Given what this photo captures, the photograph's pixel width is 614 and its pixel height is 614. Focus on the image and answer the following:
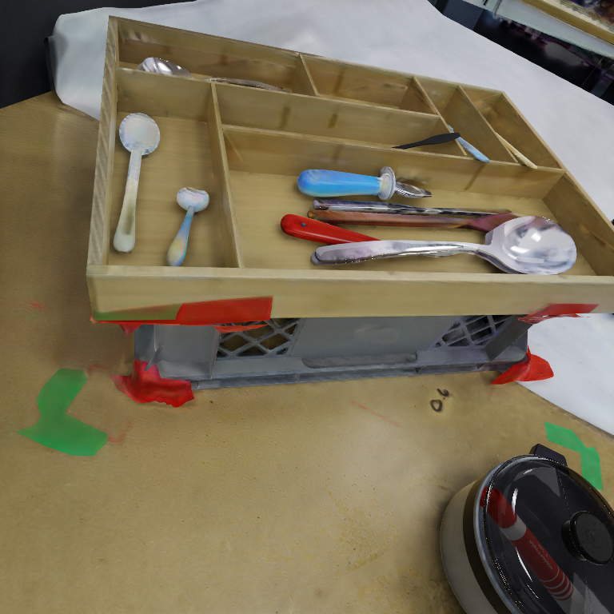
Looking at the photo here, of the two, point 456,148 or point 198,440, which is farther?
point 456,148

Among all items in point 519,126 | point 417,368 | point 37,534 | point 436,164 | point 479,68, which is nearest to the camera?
point 37,534

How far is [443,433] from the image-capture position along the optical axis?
0.43m

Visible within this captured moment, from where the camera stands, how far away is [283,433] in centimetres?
38.6

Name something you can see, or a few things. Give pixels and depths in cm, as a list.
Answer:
- serving spoon (534, 242): 41.2 cm
- brown utensil (329, 217): 36.8 cm
- blue handled utensil (380, 185): 39.7 cm
- red handled utensil (312, 233): 35.2 cm

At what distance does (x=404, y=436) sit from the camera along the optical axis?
41.5 centimetres

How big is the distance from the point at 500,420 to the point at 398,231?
21.9 centimetres

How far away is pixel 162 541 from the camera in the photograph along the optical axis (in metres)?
0.32

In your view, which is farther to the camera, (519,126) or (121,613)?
(519,126)

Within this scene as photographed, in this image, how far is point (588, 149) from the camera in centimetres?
92.0

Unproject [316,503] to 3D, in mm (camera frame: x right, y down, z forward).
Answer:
(7, 154, 359)

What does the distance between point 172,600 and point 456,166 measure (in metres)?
0.42

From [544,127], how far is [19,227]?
0.94 metres

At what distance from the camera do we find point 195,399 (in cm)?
38.3

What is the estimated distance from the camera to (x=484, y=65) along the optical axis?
1.05m

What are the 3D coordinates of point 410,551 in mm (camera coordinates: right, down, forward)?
(80, 190, 356)

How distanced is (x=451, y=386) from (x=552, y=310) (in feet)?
0.41

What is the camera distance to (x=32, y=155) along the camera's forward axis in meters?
0.50
